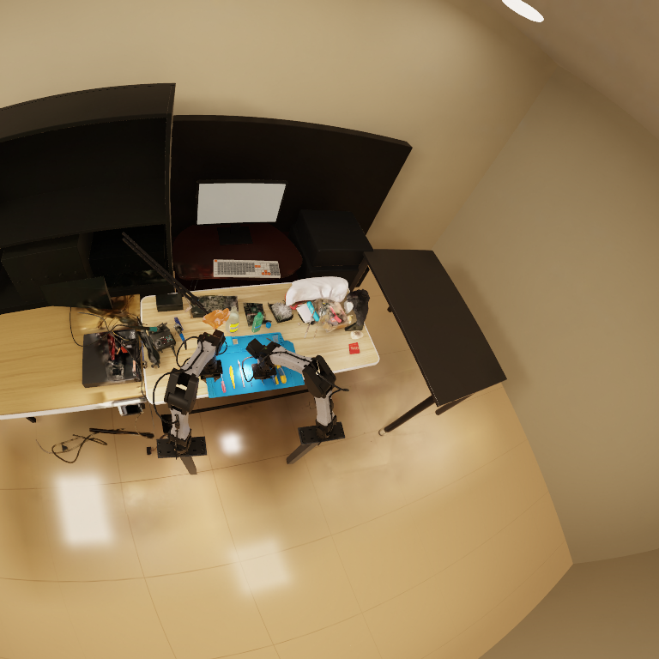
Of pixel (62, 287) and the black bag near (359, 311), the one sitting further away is the black bag near (359, 311).
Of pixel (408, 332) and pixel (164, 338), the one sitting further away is pixel (408, 332).
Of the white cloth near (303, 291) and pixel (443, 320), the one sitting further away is pixel (443, 320).
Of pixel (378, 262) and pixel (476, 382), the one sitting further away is pixel (378, 262).
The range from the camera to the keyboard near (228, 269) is 1.9 m.
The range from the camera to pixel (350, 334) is 1.8 m.
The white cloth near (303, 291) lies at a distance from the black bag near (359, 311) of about 0.3 m.
